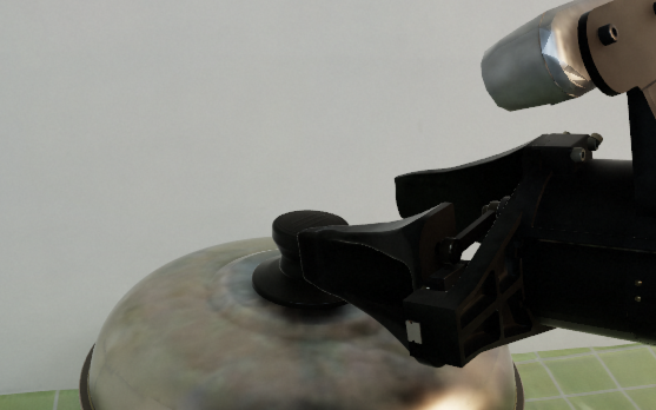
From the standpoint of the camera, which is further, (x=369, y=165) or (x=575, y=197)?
(x=369, y=165)

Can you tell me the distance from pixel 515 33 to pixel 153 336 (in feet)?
0.69

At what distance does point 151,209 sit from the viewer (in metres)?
0.56

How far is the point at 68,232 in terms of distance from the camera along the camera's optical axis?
0.56 m

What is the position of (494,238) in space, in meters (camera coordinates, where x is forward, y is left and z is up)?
(0.256, -0.053, -0.011)

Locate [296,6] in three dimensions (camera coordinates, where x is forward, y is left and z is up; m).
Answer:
(0.518, 0.020, 0.128)

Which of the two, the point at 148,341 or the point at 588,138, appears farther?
the point at 148,341

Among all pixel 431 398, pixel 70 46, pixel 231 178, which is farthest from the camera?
pixel 231 178

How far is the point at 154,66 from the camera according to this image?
523mm

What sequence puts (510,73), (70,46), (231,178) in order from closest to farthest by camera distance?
(510,73) → (70,46) → (231,178)

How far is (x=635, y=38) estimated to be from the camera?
23.4cm

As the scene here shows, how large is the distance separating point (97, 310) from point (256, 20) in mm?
244

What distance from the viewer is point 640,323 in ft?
0.81

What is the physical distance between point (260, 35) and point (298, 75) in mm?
37

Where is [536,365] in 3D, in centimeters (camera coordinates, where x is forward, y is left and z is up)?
(64.3, -16.7, -12.9)

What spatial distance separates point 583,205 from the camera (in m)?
0.25

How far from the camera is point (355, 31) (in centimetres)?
53.0

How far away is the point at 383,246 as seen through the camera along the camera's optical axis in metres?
0.27

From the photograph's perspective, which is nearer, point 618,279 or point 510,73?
point 510,73

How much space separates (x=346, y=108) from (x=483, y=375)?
9.99 inches

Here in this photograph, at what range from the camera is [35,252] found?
0.57 m

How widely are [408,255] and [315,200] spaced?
0.32 metres

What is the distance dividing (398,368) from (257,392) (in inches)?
2.37
